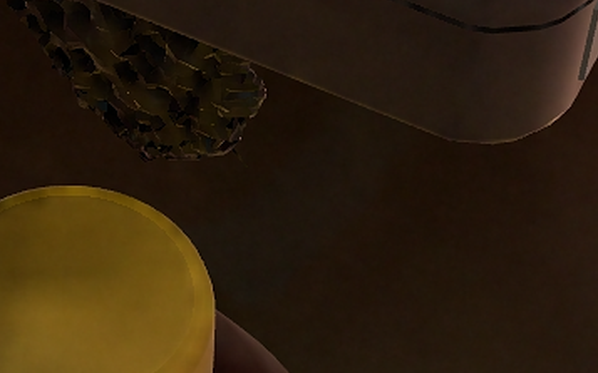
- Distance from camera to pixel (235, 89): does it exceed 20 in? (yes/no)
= No.
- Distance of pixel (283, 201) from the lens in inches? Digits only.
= 14.8
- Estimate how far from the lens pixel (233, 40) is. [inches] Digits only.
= 5.8
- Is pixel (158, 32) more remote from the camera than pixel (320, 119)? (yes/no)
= No.
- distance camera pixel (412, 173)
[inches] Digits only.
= 14.0
